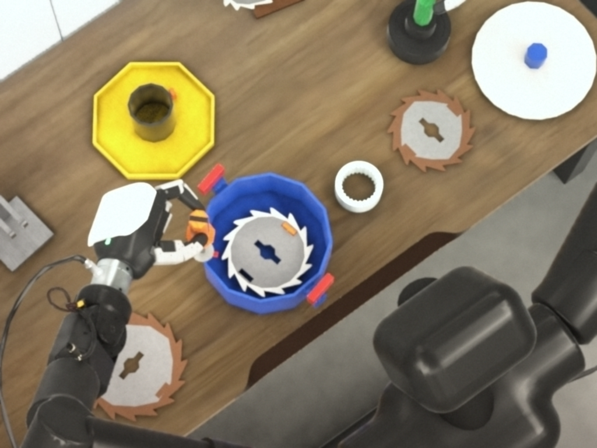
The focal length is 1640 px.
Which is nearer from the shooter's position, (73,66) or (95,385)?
(95,385)

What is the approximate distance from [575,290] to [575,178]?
1294 millimetres

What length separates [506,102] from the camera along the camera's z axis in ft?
7.97

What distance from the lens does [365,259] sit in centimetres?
237.8

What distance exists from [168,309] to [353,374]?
81.8 cm

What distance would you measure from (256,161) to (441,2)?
0.36 m

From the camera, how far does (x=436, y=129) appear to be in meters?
2.43

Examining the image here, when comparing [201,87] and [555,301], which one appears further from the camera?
[201,87]

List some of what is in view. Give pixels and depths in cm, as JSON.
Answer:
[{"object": "small brown-rimmed blade", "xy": [401, 129], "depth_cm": 242.5}, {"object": "drip tray", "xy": [183, 126], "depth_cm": 242.2}, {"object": "lid", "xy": [557, 67], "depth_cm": 244.5}]

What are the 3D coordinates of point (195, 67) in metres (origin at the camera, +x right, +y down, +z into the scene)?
(-0.153, -0.233, 2.451)

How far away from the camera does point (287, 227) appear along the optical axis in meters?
2.36

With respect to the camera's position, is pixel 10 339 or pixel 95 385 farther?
pixel 10 339

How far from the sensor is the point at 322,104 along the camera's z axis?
2.44m

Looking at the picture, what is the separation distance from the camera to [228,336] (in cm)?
234.6

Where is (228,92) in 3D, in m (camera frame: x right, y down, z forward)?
(-0.104, -0.195, 2.442)

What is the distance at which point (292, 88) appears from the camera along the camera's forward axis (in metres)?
2.44

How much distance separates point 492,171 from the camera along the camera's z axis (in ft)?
7.92

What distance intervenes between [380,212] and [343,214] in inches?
2.15
